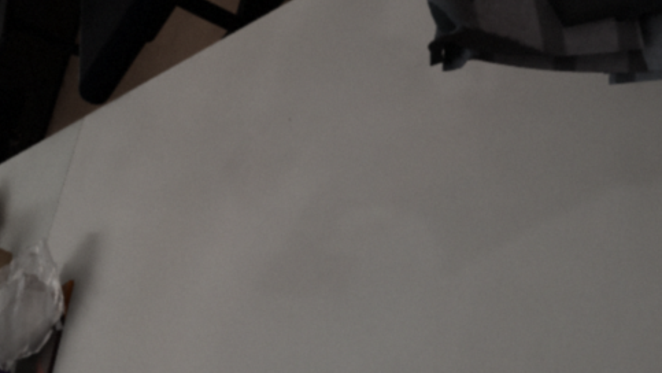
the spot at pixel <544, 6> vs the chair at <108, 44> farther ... The chair at <108, 44>.
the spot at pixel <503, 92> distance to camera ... 48.4 cm.
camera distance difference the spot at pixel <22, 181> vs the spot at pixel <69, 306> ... 33.1 cm.
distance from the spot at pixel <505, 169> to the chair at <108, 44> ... 173.9 cm.
